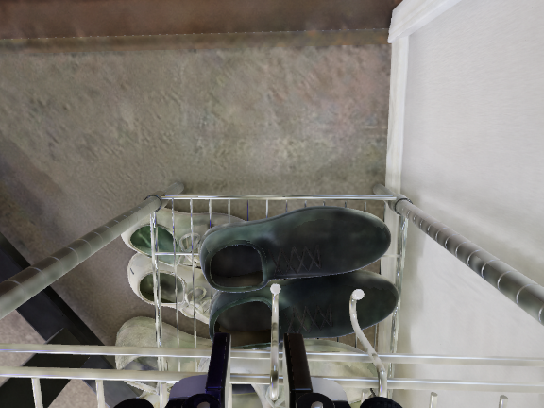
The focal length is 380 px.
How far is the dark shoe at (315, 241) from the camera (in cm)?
54.0
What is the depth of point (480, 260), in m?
0.335
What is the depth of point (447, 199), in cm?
48.5
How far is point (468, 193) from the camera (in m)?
0.429
